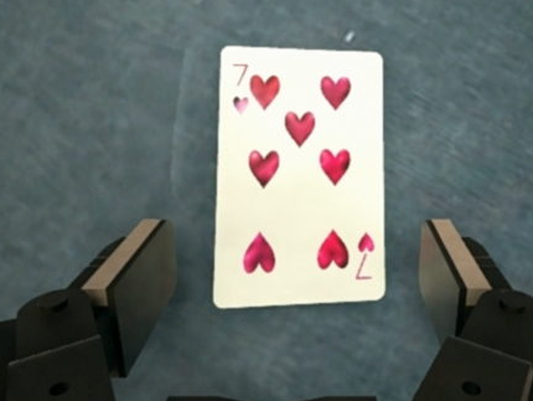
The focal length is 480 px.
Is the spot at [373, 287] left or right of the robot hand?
Right
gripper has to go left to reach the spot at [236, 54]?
Yes
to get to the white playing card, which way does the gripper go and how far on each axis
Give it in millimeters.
2 millimeters left, 20 millimeters up, 35 millimeters forward
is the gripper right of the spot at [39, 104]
Yes
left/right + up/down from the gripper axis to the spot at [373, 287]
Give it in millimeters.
23 millimeters right, 19 millimeters down
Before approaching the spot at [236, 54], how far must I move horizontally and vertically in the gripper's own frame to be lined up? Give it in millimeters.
24 millimeters left, 50 millimeters up
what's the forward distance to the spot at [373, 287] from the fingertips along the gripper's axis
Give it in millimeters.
Approximately 10 millimeters
